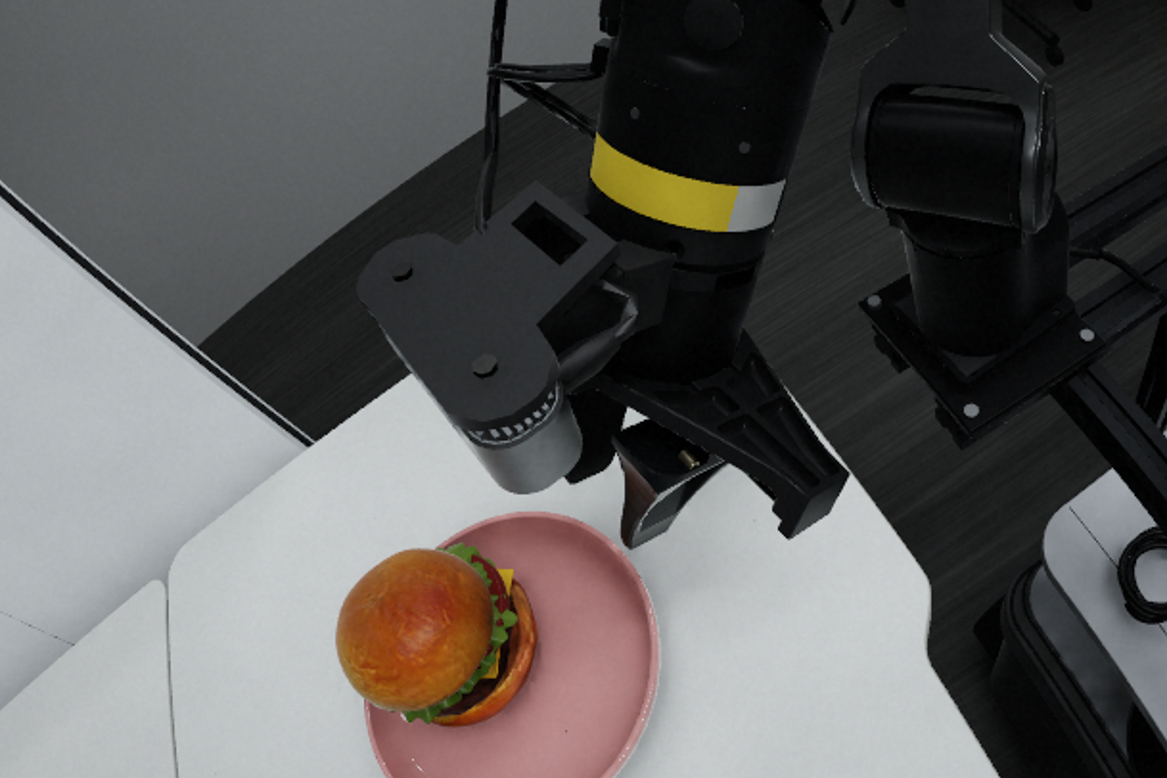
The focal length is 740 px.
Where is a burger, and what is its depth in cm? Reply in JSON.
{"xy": [458, 671], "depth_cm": 39.2}
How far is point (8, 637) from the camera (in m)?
0.701
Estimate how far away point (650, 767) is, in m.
0.397
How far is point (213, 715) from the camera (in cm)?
56.4
